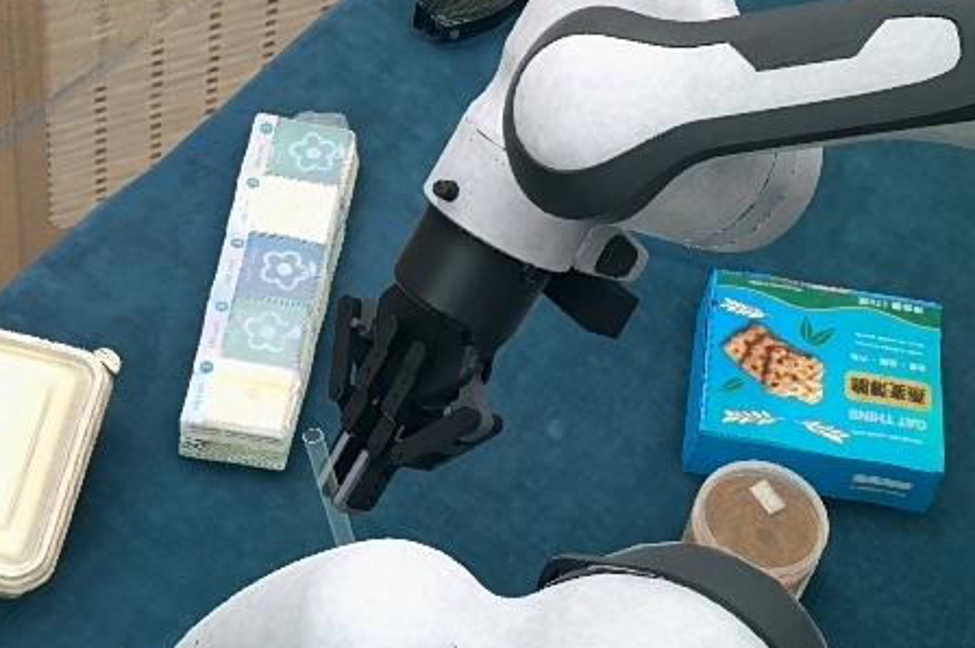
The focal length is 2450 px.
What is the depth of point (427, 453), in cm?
128.3
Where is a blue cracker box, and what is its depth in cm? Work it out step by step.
Location: (804, 368)
Endpoints: (692, 368), (942, 410)
Size in pixels = sqrt((942 - 692)^2 + (410 - 368)^2) = 254 px
Physical size ≈ 16.3 cm
Distance = focal length * physical size / size in pixels = 2450 * 16.3 / 254 = 157.2 cm
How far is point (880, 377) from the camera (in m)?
1.62
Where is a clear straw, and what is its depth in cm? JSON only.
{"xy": [347, 538], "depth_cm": 134.7}
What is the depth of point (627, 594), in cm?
92.9
